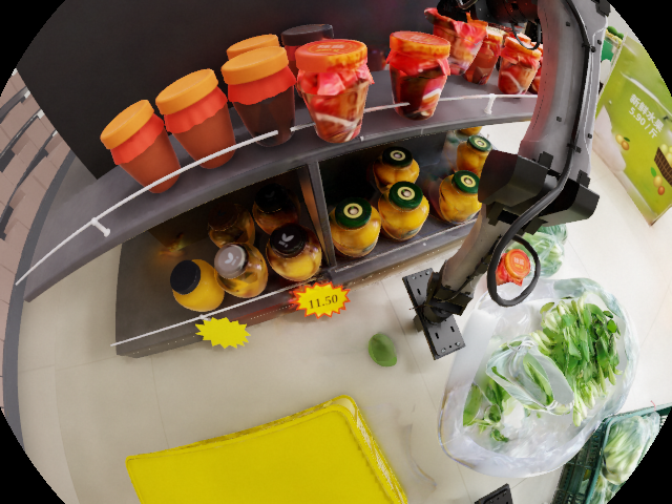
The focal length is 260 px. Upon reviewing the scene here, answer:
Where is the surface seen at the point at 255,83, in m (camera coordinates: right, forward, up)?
(-0.095, 0.246, 0.199)

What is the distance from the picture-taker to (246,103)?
26.2cm

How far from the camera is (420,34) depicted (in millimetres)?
266

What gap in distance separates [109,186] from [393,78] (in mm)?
572

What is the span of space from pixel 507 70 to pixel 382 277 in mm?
628

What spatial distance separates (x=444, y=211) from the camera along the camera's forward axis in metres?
0.66

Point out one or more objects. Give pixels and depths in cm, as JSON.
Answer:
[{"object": "peach jar", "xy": [291, 253], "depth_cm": 52.2}, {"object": "clear plastic bag", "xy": [520, 344], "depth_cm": 42.5}, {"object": "relish jar", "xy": [147, 159], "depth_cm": 26.4}]

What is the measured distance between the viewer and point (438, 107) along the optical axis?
37.6 cm

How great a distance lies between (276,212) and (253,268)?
0.15 m

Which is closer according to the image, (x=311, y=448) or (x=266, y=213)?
(x=311, y=448)

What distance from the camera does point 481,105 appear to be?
383mm

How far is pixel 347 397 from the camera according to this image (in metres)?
0.56

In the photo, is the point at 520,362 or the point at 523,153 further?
the point at 520,362

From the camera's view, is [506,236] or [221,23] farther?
[221,23]

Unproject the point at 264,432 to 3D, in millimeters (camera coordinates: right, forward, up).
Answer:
(-111, 315, -278)

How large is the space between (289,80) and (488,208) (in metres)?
0.29

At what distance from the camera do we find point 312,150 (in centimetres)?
33.4

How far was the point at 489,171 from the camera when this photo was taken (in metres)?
0.23
